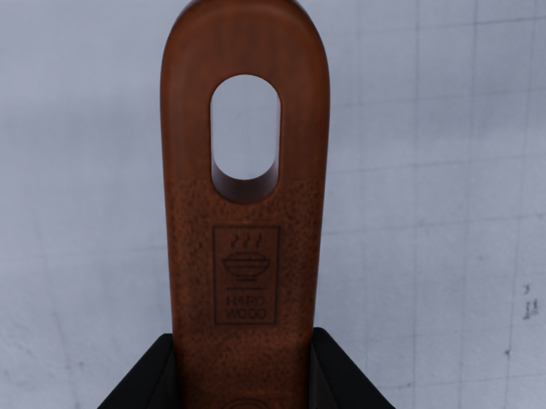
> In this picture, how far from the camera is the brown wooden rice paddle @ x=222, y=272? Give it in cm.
9.5 centimetres
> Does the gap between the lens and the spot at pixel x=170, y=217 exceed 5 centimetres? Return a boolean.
True
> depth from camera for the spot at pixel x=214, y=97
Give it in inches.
7.8 inches
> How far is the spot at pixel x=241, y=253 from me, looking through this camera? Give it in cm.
9.4 centimetres
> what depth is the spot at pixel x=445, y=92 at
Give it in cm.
20.2 centimetres
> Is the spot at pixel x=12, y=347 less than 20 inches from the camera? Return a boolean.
True
